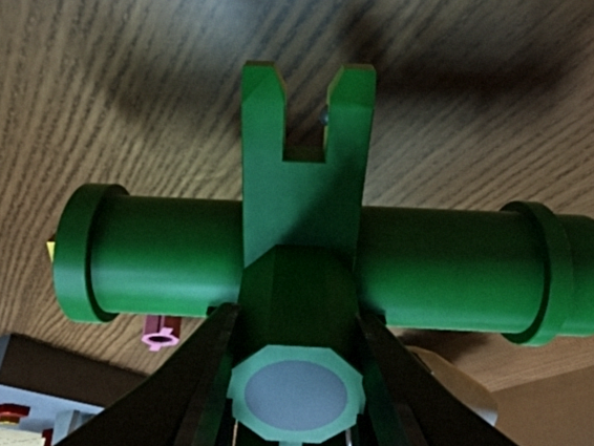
Length of the straight line joining the spot at [288, 89] and the fitting @ [121, 259] (cm)? Reply in plain English. The distance is about 7.4 cm.
Please tell me the depth of the fitting @ [121, 259] as seen from the camera. Use cm. Reply in plain English. Looks like 11.0 cm.
Distance, the spot at [390, 39] to the spot at [8, 184] (cm)? Reply in plain English. It's about 15.4 cm.
Is it the spot at [539, 246] or the spot at [8, 184] that's farther from the camera? Reply in plain English. The spot at [8, 184] is deeper.
From this vantage point, how far off is the spot at [77, 194] (cm)? Reply in plain English. It's about 11.4 cm away.
Between the spot at [216, 302] and the spot at [288, 89], what's closest to the camera? Reply in plain English. The spot at [216, 302] is in front.
